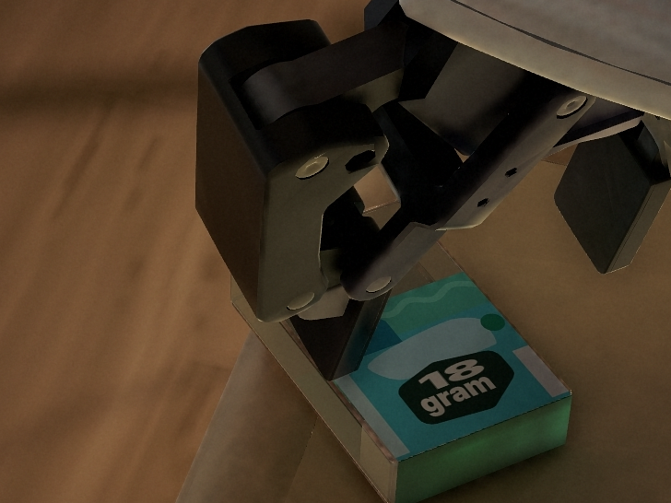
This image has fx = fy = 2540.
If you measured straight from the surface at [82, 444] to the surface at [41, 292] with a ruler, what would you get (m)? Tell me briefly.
Approximately 0.15 metres.

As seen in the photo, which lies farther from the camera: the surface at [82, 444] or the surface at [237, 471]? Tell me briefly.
the surface at [82, 444]

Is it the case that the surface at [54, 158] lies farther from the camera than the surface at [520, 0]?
Yes

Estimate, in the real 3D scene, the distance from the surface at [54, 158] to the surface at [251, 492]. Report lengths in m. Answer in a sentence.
It's about 1.32 metres.

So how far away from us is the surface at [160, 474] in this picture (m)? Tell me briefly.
About 1.59 metres.

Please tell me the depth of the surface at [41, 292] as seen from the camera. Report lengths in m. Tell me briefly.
About 1.71 metres from the camera.

